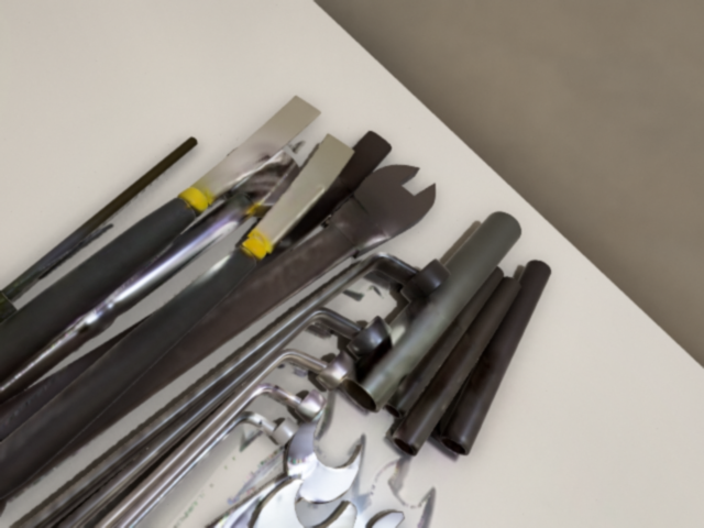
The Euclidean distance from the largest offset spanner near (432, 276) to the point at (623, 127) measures 6 inches.
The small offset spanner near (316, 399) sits 9 inches from the camera.
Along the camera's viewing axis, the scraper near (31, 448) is 7 inches out.
